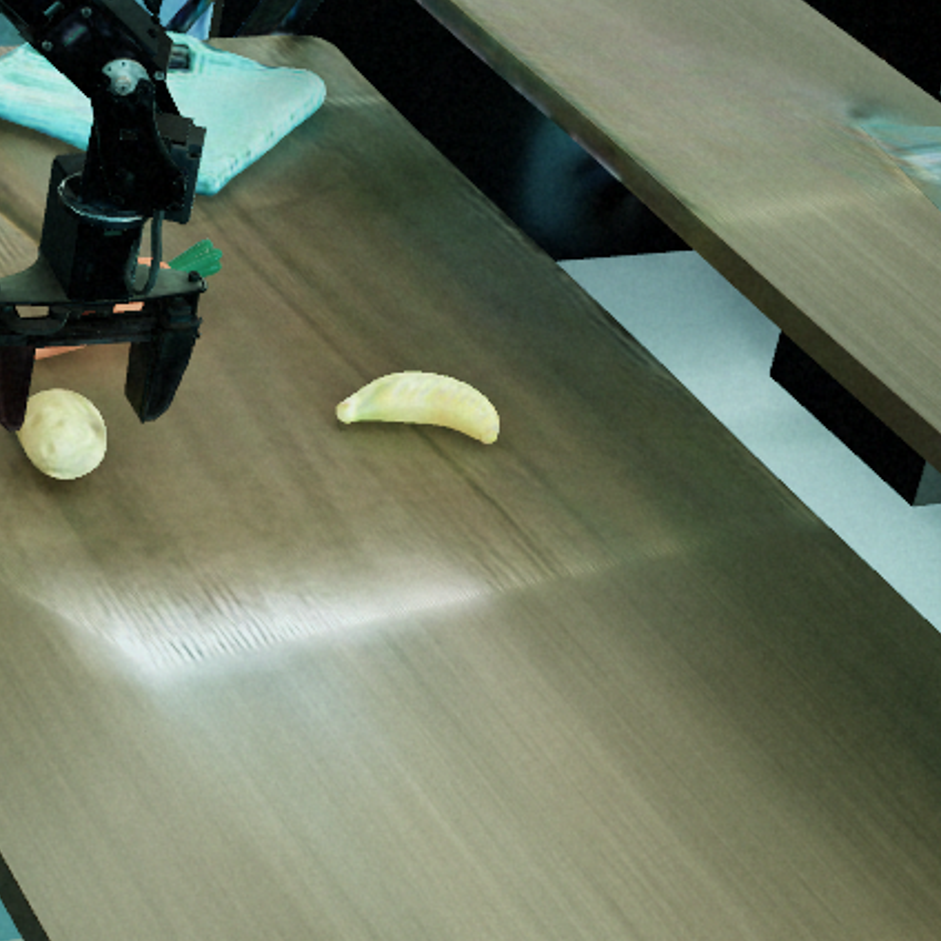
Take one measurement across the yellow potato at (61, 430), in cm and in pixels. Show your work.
Actual span ~ 4.1 cm
Edge pixels: (42, 392), (83, 474)
Apparent span = sqrt((83 - 42)**2 + (474 - 392)**2) = 92 px
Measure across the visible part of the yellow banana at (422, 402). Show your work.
Actual span ~ 6.5 cm
Edge pixels: (355, 393), (496, 413)
Apparent span = sqrt((496 - 355)**2 + (413 - 393)**2) = 142 px
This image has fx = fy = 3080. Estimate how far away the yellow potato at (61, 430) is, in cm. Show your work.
Distance = focal length * actual span / apparent span = 3080 * 4.1 / 92 = 137.3 cm
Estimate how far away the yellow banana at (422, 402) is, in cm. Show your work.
Distance = focal length * actual span / apparent span = 3080 * 6.5 / 142 = 141.0 cm
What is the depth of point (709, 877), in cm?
114.5
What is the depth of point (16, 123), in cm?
162.2
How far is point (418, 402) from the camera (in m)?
1.400
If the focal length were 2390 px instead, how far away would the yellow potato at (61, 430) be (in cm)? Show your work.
Distance = focal length * actual span / apparent span = 2390 * 4.1 / 92 = 106.5 cm
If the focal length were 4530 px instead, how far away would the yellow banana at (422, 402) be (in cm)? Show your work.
Distance = focal length * actual span / apparent span = 4530 * 6.5 / 142 = 207.4 cm
